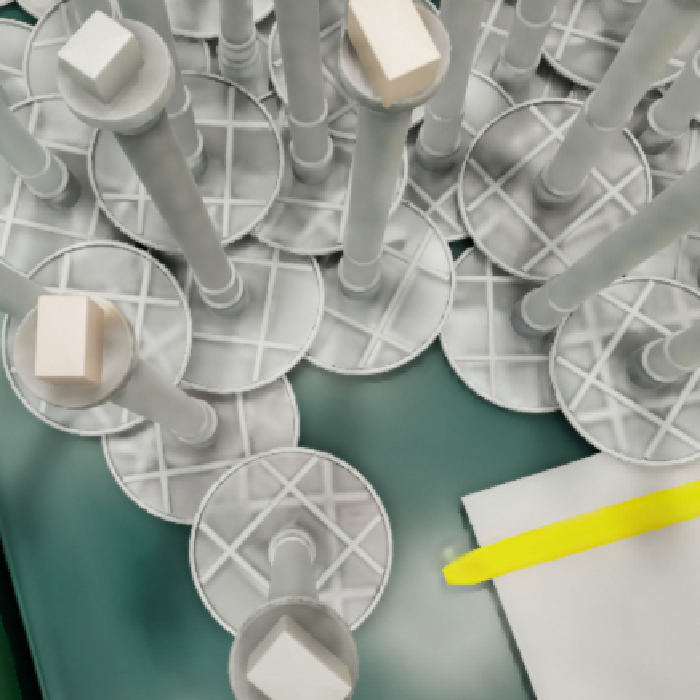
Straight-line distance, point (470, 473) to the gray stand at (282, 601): 17.3 centimeters.
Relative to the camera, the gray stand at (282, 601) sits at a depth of 10.8 centimeters.
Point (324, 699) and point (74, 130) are 29.4 centimeters apart.
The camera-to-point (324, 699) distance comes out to 9.5 centimeters.
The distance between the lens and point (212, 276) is 23.1 centimeters.
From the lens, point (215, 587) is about 23.5 centimeters away.
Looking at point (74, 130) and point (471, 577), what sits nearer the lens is point (471, 577).
